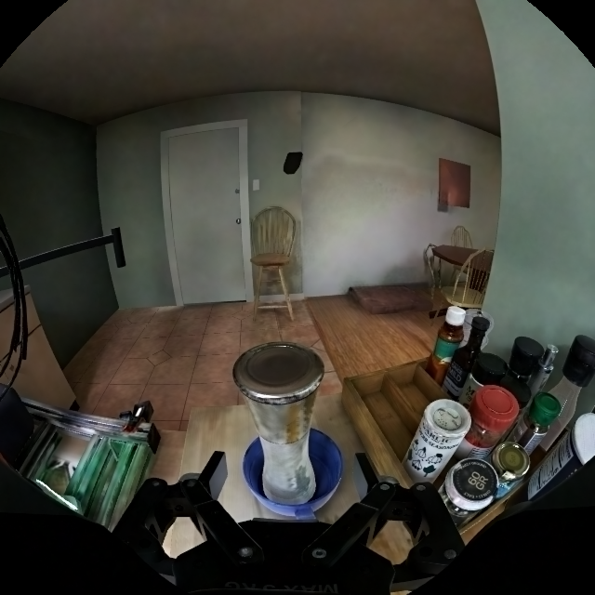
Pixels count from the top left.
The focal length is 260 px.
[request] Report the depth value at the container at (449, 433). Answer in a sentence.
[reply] The estimated depth of the container at (449, 433) from the camera is 179 millimetres.
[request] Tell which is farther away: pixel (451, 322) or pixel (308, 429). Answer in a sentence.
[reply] Looking at pixel (451, 322) and pixel (308, 429), the one further back is pixel (451, 322).
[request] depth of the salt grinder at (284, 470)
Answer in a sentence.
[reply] The salt grinder at (284, 470) appears at a camera distance of 199 millimetres.
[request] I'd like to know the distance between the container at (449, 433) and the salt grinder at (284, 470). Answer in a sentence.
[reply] From the container at (449, 433) to the salt grinder at (284, 470) it is 151 millimetres.
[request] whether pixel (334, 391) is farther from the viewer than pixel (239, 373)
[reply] Yep
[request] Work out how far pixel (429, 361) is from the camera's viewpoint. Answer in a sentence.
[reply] In camera coordinates, pixel (429, 361) has a depth of 369 millimetres.
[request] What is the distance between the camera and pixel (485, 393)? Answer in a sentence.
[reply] Looking through the camera, pixel (485, 393) is about 208 millimetres away.
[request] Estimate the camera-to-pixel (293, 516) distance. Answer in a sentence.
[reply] Pixel (293, 516) sits 212 millimetres from the camera.
